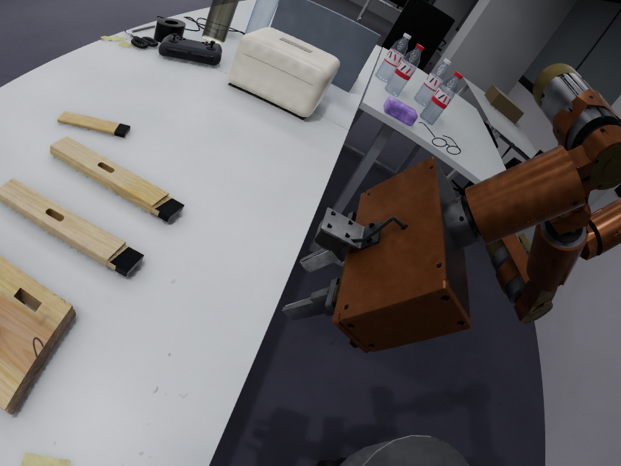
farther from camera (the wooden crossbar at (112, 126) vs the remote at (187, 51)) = remote
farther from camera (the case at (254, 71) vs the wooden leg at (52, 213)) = case
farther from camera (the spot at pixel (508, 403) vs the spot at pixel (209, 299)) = spot at pixel (508, 403)
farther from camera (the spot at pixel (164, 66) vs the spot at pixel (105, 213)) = spot at pixel (164, 66)
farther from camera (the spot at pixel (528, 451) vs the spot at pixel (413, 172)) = spot at pixel (528, 451)
